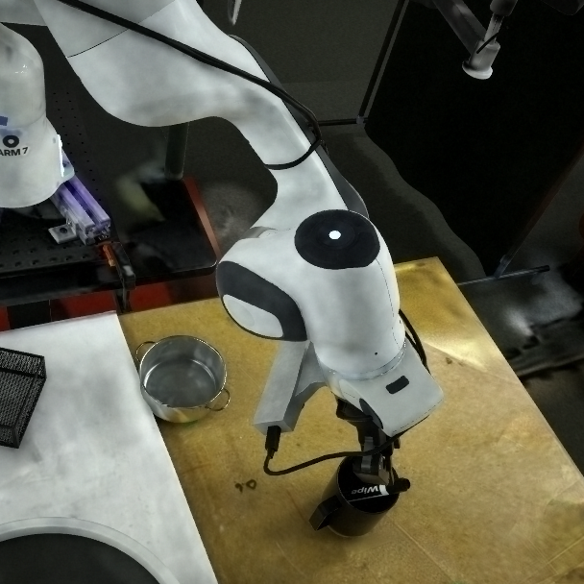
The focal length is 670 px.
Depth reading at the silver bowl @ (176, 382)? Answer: 0.983 m
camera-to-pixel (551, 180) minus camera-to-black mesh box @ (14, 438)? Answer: 1.086 m
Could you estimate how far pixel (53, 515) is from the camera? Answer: 0.829 m
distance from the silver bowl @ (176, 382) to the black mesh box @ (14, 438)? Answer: 0.232 m
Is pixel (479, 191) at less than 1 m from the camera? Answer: No
